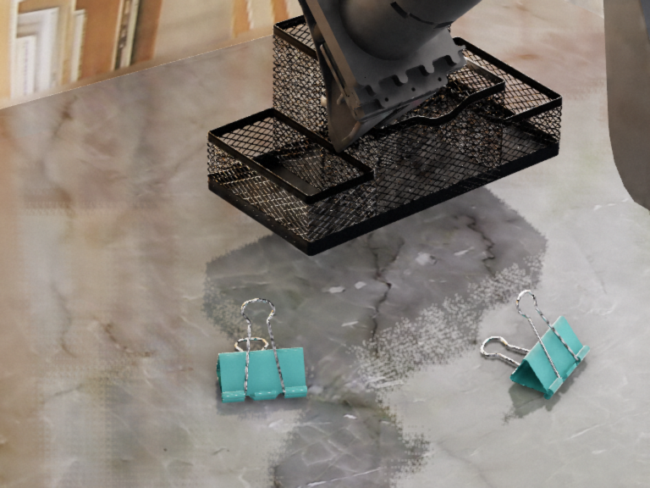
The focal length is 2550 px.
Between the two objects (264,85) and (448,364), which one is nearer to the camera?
(448,364)

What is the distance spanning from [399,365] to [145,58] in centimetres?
35.8

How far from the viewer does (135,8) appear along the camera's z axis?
1.698 meters

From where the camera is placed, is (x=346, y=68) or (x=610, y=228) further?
(x=610, y=228)

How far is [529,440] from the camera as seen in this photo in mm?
1449

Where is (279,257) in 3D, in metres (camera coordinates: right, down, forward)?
(-0.028, 0.009, 1.576)

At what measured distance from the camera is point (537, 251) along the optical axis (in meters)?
1.594

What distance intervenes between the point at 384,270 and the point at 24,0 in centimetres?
29.8

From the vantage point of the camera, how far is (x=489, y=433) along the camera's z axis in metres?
1.452

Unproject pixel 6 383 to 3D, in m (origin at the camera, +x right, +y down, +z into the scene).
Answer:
(-0.183, 0.080, 1.466)

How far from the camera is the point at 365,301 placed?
1.545m

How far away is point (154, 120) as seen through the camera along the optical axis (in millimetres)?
1690

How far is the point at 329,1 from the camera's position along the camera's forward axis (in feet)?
4.751

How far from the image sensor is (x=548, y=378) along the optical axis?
1479 mm

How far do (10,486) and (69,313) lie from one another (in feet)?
0.511

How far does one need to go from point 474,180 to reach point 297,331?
0.509ft

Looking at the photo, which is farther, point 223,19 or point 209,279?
point 223,19
